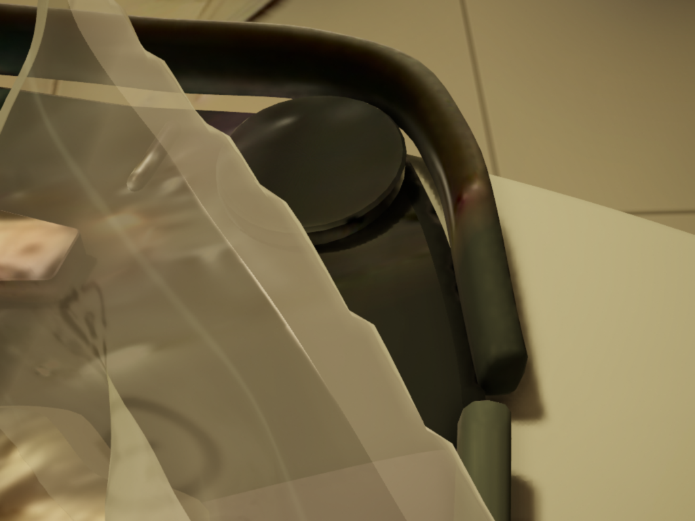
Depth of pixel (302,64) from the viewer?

about 27.8cm

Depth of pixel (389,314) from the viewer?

about 23.8cm

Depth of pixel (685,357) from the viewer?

about 24.9cm

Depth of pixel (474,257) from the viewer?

about 23.4cm

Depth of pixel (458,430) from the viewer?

about 21.1cm

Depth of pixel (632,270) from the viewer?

about 26.6cm

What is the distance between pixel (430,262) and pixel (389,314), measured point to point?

about 2.0cm

